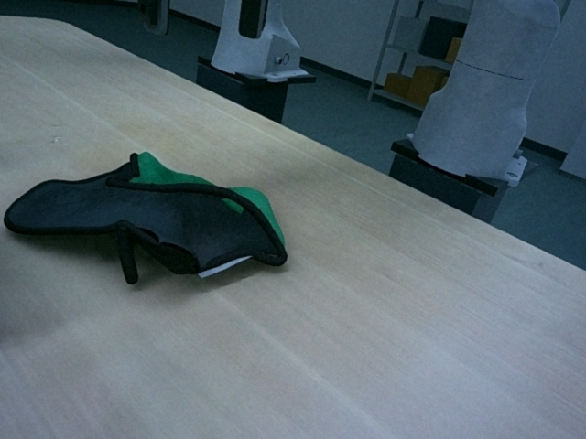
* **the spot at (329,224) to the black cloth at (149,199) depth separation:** 10.4 centimetres.
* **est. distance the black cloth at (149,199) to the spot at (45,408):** 16.1 centimetres.
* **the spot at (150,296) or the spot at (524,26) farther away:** The spot at (524,26).
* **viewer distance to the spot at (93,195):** 34.9 centimetres.
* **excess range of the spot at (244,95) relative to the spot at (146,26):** 57.0 centimetres.
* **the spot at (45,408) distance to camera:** 22.1 centimetres.
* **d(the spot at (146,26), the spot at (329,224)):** 23.7 centimetres.
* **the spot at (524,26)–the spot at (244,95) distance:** 51.4 centimetres.
